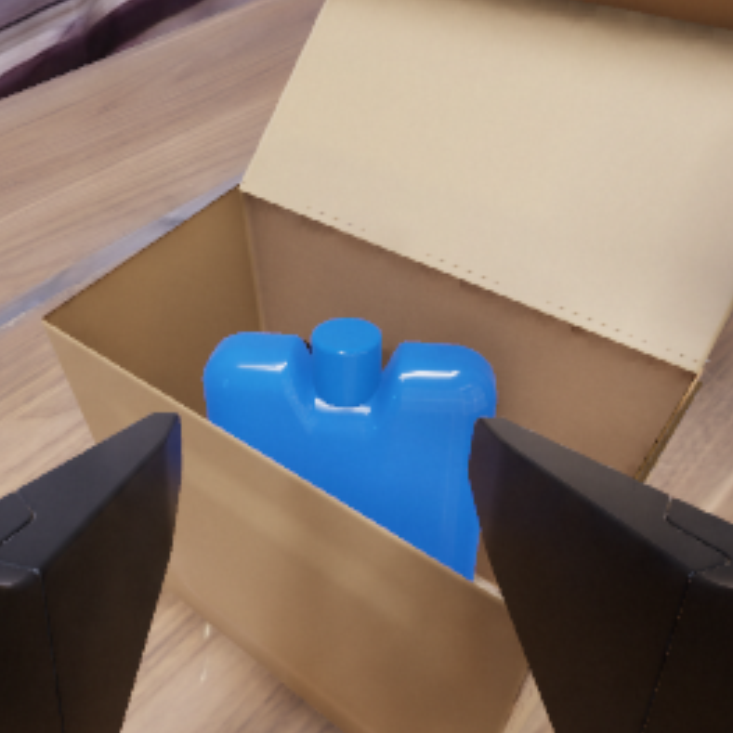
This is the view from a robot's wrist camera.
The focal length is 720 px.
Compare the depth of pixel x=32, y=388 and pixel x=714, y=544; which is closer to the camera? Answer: pixel x=714, y=544
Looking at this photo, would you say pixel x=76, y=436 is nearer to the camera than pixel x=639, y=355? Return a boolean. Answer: false
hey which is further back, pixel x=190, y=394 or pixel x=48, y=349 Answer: pixel x=48, y=349
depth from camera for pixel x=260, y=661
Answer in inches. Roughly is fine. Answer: 11 inches
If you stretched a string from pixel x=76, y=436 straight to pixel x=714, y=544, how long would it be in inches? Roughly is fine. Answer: 13 inches
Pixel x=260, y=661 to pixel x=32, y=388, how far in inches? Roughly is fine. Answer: 8 inches
